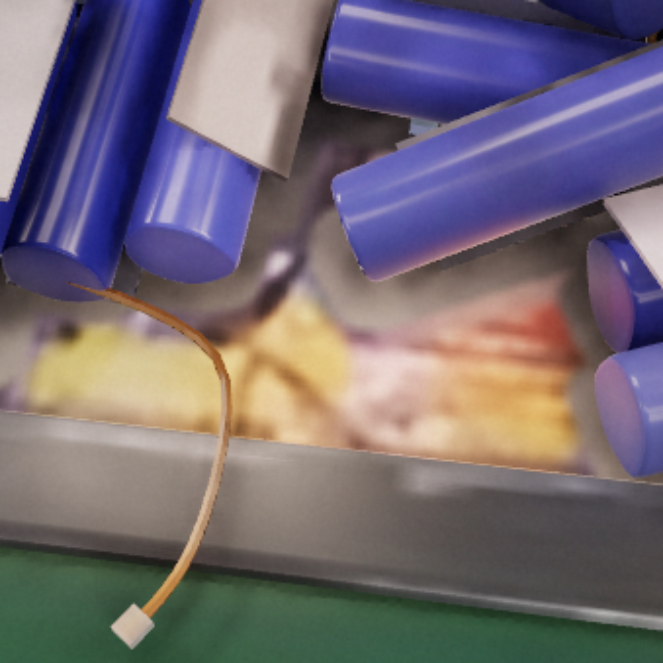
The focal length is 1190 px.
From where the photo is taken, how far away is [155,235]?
19.7cm

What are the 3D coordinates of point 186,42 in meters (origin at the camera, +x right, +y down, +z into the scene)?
(-0.026, -0.052, 0.214)

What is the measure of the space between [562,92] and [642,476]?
0.202ft

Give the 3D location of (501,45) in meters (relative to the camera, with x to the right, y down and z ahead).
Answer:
(0.029, -0.049, 0.211)

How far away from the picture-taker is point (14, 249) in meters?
0.19

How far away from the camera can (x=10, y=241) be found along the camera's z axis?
194 mm

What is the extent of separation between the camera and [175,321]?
0.669 ft

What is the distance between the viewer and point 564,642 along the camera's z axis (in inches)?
7.43

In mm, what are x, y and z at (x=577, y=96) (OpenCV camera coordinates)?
(38, -36, 189)

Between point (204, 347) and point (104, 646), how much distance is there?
0.05m

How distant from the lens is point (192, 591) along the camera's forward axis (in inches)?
7.55

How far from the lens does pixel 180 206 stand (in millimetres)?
197

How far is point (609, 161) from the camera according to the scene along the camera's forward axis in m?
0.19

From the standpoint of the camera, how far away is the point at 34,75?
19.0cm
